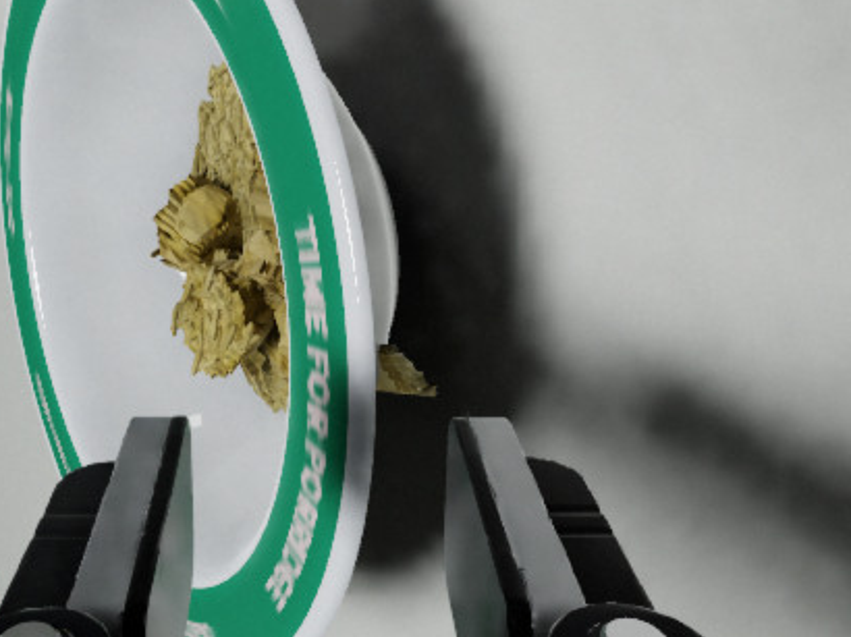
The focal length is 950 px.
What is the lateral distance, with direction, from the gripper tips to the surface at <40, 511>? Tell me briefly. 125mm left to line up with the surface at <40, 511>.
How far ahead of your fingertips is the surface at <40, 511>, counting only the way the gripper faces? Tell me briefly. Around 297mm forward.
